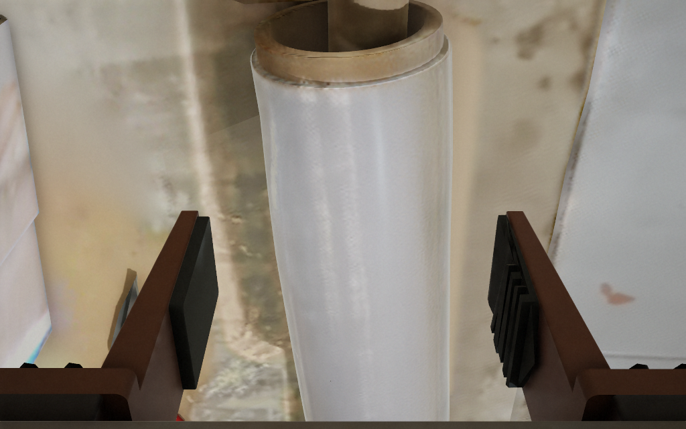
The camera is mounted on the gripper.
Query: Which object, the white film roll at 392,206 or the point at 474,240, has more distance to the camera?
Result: Farther: the point at 474,240
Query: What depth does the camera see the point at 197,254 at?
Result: About 16.2 cm.
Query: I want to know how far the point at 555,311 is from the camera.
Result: That's 14.4 cm.
